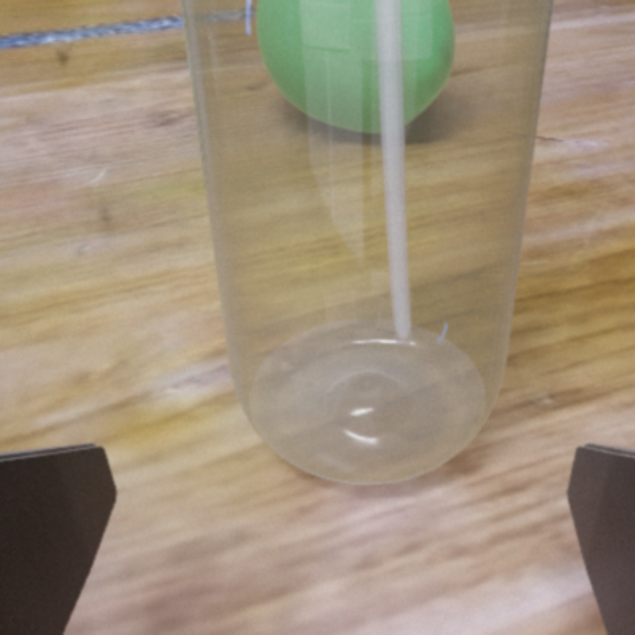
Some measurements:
* **the clear spray bottle offset from gripper (L/R) (centimeters; count right as positive):** 0.5
* **TCP to the clear spray bottle along tool axis (centimeters):** 1.3
* **remaining stroke from the gripper tips to the point at 2,308 (centimeters):** 8.2
* **lateral move to align with the point at 2,308 (centimeters; positive means right):** -9.4
